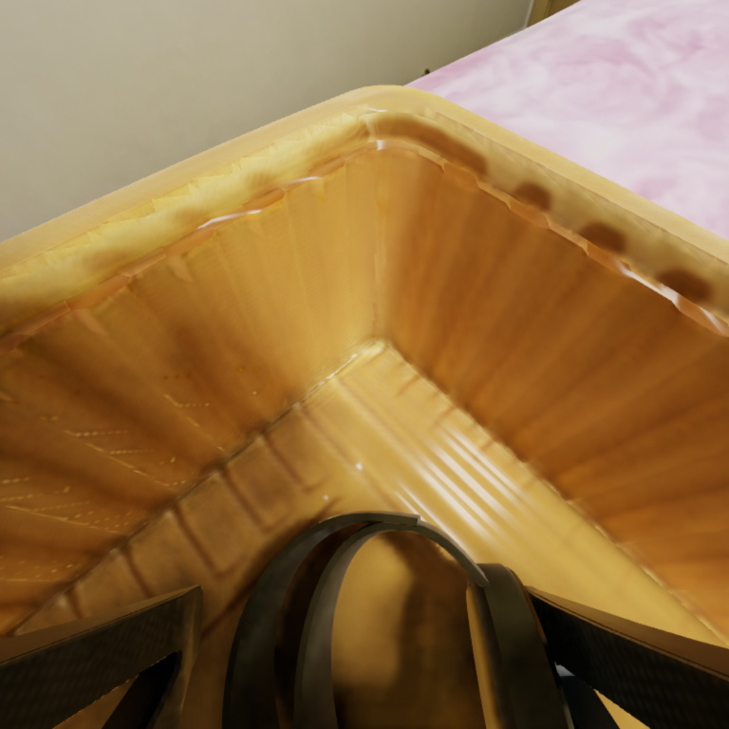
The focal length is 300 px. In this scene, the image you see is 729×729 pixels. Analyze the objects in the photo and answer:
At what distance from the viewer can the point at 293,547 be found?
0.216 ft

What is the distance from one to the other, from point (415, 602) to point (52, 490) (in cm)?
8.7

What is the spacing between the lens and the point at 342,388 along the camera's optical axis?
0.104 metres

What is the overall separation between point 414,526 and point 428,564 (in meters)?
0.029

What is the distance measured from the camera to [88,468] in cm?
6.6

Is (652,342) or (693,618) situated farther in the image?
(693,618)

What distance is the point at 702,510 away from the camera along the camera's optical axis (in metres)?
0.068

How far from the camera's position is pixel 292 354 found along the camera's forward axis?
9.0cm

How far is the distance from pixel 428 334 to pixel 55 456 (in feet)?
0.310

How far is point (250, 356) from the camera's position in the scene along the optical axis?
0.257 ft

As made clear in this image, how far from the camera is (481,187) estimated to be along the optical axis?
6.8 cm

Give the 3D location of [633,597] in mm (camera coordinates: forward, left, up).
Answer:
(82, -73, -63)

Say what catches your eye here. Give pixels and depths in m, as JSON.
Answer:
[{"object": "dark wristwatch", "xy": [523, 644], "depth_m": 0.048}]

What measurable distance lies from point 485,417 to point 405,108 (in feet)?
0.281

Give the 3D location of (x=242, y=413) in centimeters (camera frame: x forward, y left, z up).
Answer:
(8.8, 3.6, -1.4)

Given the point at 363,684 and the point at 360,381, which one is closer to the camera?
the point at 363,684

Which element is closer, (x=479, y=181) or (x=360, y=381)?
(x=479, y=181)

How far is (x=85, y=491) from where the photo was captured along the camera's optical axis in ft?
0.221
